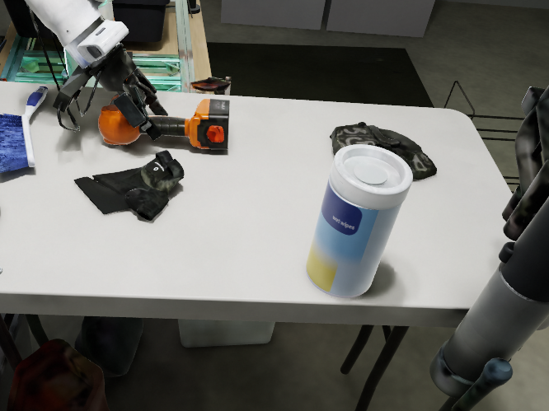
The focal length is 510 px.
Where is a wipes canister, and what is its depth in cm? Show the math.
Pixel: (335, 267)
Edges: (314, 229), (382, 255)
Apparent size = sqrt((382 - 314)**2 + (255 - 229)**2) = 73 px
Physical size ~ 10.6 cm
Depth = focal length * physical size / apparent size = 510 * 10.6 / 73 = 74.1 cm
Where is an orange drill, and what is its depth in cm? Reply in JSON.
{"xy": [197, 129], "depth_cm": 98.4}
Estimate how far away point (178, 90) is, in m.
1.38
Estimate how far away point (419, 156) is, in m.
1.04
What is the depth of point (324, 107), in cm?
118.0
